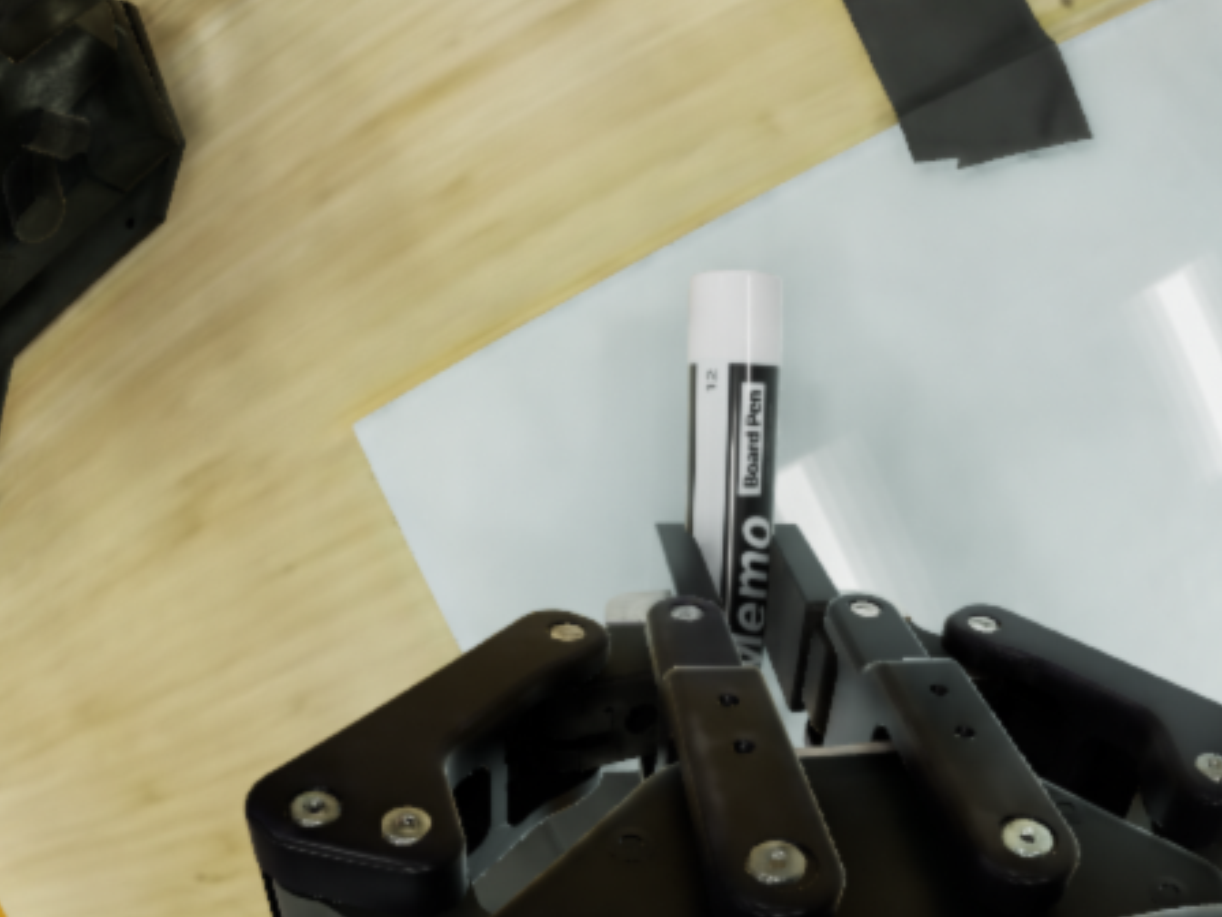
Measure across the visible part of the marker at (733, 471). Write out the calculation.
True span ≈ 1.7 cm
Edge pixels: (687, 470), (776, 472)
Span in pixels = √((776 - 687)² + (472 - 470)²) = 89 px
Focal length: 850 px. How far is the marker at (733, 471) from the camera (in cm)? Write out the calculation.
Depth = focal length · true span / span in pixels = 850 · 1.7 / 89 = 16.2 cm
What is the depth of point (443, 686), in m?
0.103
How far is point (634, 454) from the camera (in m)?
0.199
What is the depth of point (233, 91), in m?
0.228
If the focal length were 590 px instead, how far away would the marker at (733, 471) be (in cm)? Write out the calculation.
Depth = focal length · true span / span in pixels = 590 · 1.7 / 89 = 11.3 cm
